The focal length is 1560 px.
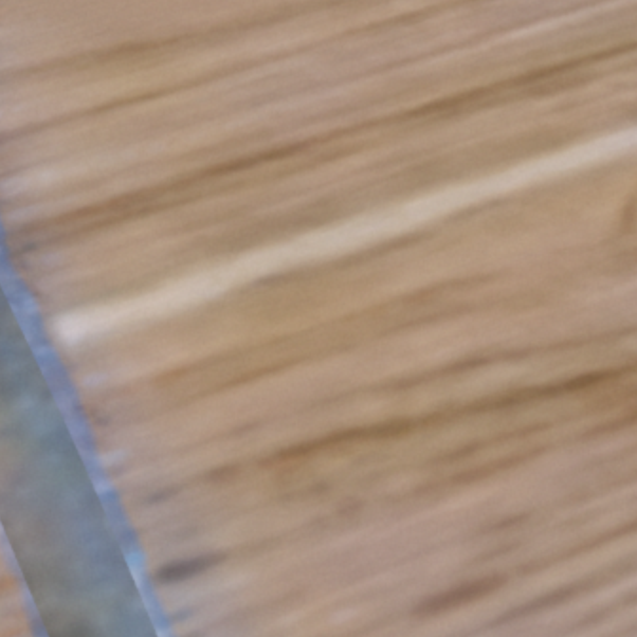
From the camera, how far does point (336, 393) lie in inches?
9.99

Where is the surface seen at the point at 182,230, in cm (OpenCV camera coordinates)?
(-2.4, -1.6, 27.7)

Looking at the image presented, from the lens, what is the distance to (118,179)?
0.28m

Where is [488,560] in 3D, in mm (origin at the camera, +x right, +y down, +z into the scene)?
(25, 36, 234)

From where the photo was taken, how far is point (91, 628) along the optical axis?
0.23 meters

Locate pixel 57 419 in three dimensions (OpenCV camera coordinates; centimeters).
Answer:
(-4.2, 1.6, 25.1)

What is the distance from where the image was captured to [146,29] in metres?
0.31

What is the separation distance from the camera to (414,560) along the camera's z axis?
23.4cm

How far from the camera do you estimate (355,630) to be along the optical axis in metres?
0.23

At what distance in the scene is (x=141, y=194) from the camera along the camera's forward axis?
28.3 centimetres

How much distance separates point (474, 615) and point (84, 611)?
57 mm

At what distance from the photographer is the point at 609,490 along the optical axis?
24.1 cm

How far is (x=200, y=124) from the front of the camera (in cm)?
29.4
